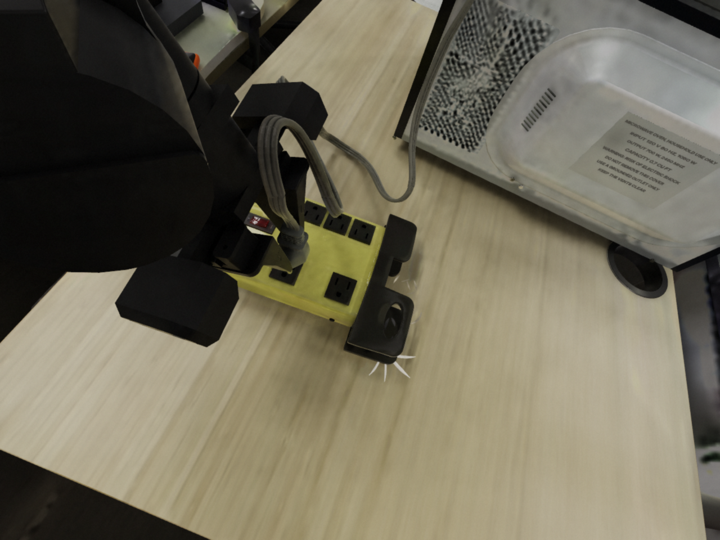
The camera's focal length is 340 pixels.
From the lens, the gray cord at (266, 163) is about 17.3 centimetres away.
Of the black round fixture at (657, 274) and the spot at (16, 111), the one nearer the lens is the spot at (16, 111).
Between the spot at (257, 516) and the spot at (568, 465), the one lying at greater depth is the spot at (568, 465).
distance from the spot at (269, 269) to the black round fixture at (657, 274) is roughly 55.0 centimetres
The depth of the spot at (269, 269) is 33.4 centimetres.
